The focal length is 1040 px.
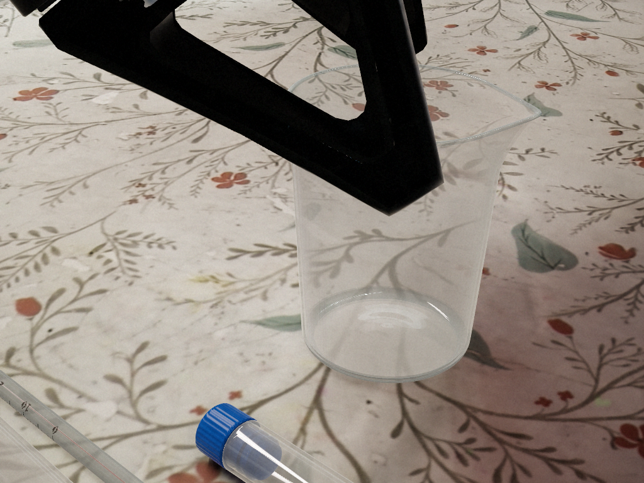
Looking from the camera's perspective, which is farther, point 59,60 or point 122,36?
point 59,60

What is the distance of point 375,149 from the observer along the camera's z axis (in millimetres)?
207

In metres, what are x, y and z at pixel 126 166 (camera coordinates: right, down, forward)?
(-0.073, -0.028, 0.388)

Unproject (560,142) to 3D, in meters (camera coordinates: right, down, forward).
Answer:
(0.095, -0.040, 0.416)

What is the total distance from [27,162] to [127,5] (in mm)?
207

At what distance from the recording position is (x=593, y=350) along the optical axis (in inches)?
11.27

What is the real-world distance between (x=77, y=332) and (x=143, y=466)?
6.2 cm

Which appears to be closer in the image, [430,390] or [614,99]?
[430,390]

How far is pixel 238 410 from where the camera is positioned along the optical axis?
24.0 cm

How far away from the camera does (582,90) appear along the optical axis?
0.470 meters

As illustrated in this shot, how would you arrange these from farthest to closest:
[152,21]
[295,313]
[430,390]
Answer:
1. [295,313]
2. [430,390]
3. [152,21]

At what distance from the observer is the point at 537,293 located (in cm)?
31.3

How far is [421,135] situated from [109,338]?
124mm

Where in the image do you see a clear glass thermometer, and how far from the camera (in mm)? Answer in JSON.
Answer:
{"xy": [83, 455], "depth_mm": 237}

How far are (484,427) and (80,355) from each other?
4.28 inches

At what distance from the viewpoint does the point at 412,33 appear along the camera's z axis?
295mm

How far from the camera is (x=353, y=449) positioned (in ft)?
0.812

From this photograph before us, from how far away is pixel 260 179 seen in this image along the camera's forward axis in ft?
1.246
